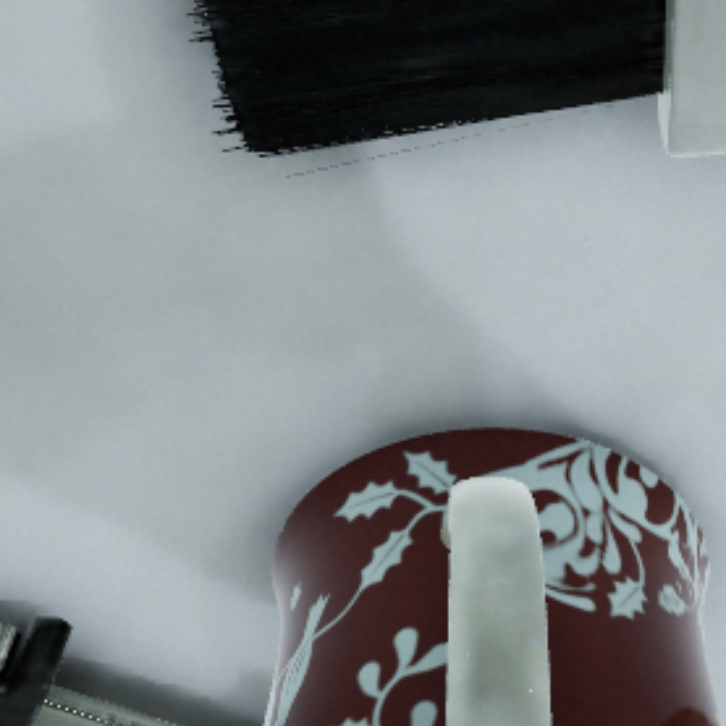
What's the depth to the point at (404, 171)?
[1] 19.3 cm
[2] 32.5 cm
[1]
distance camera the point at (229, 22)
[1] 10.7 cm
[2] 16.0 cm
[2]
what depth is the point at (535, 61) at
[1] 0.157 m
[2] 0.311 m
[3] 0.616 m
[1]
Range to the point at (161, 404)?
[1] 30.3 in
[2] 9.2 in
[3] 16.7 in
[2]
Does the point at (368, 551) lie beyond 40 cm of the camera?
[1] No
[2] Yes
[1]
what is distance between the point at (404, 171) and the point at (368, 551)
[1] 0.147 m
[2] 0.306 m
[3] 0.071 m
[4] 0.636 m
[3]
